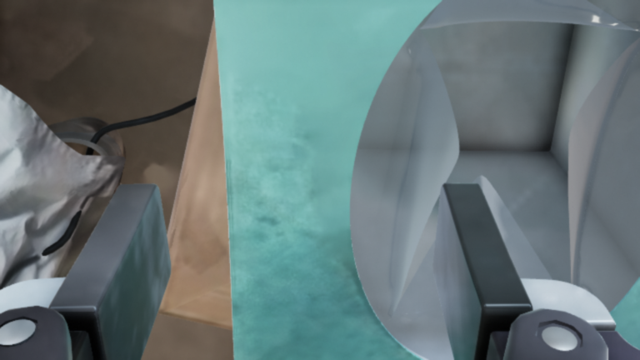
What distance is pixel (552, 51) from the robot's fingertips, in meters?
0.158 m away.
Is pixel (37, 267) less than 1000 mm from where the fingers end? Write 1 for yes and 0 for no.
1
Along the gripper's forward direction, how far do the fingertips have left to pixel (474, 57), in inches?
Looks like 5.0 in.
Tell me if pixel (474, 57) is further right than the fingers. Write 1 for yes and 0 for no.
1
